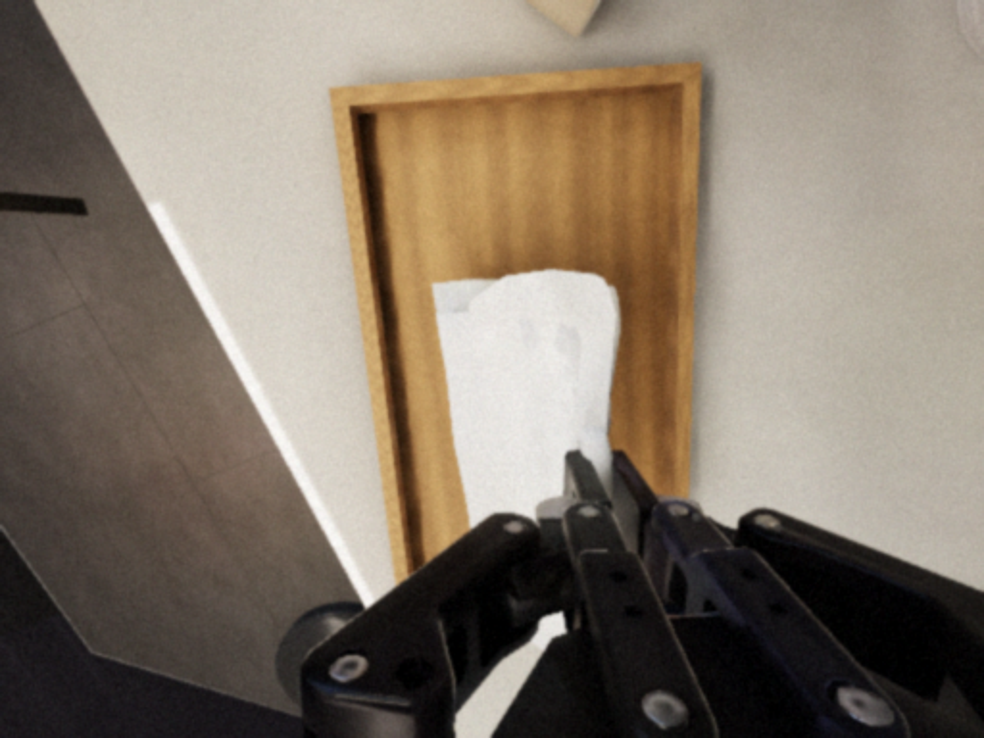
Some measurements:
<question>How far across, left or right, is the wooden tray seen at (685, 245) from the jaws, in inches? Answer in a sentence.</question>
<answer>The lateral offset of the wooden tray seen at (685, 245) from the gripper fingertips is 2.6 in right.</answer>
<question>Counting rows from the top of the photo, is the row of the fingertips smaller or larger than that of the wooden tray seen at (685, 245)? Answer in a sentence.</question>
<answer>The row number is larger for the fingertips.</answer>
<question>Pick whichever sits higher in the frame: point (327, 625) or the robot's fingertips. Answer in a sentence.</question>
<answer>In the frame, the robot's fingertips appear higher than point (327, 625).</answer>
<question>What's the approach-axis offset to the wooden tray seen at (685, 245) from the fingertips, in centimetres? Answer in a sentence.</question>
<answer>The axial distance from the jaws to the wooden tray seen at (685, 245) is 10.9 cm.</answer>
